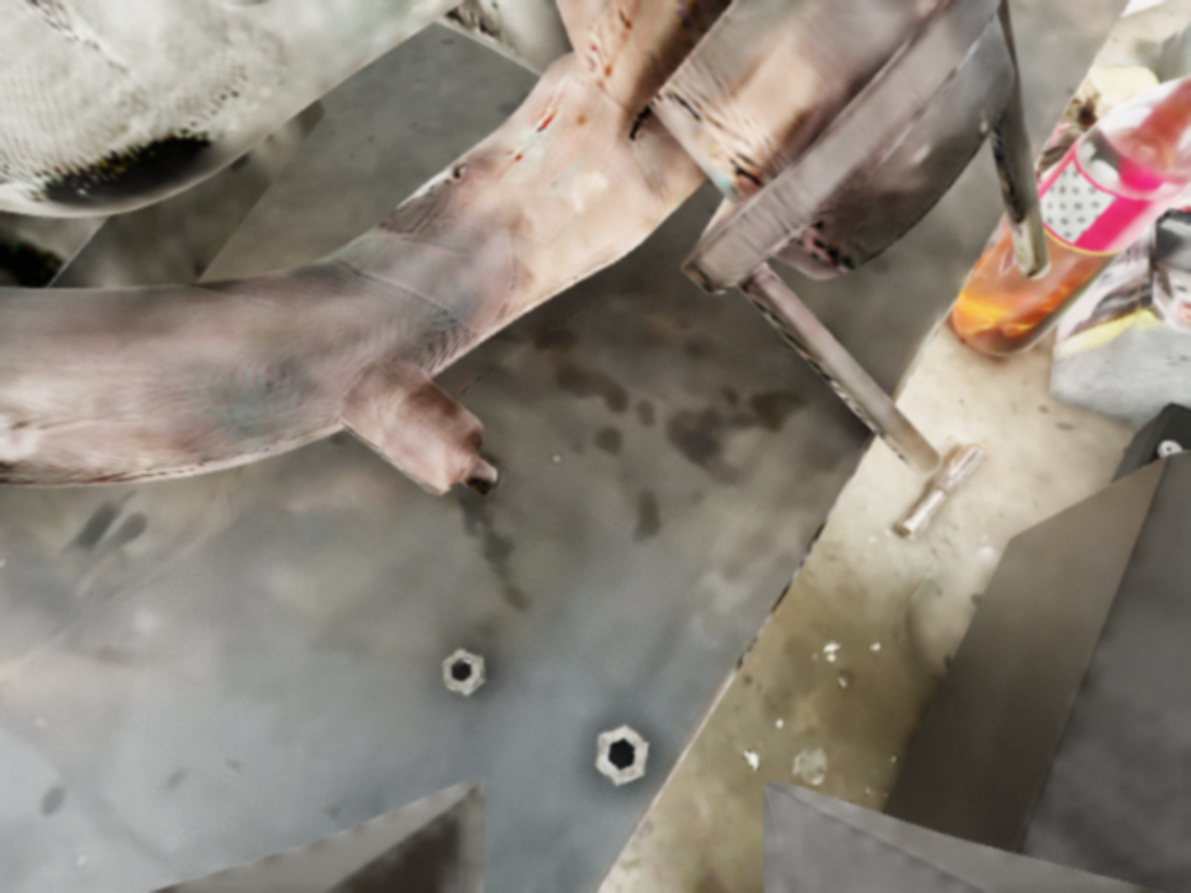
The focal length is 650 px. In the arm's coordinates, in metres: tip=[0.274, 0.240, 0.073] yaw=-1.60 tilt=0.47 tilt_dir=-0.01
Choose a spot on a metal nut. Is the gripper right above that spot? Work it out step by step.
Metal nut: pixel (641, 750)
Going straight down, the gripper lands at: (613, 799)
Gap right in the image ≈ 0.006 m
Gap up in the image ≈ 0.010 m
Image right, in the arm's axes = (cos(yaw), sin(yaw)) = (cos(-1.60), sin(-1.60)) = (-0.029, -1.000)
Image up, in the arm's axes = (-sin(yaw), cos(yaw)) = (1.000, -0.029)
Move = gap right × image right + gap up × image up = 0.006 × (-0.029, -1.000) + 0.010 × (1.000, -0.029) = (0.010, -0.006) m
Target = tip + move = (0.274, 0.240) + (0.010, -0.006) = (0.284, 0.234) m
Length of the move = √(0.010² + (-0.006)²) = 0.012 m
Lined up (within 0.02 m)? 0.012 < 0.02, so yes
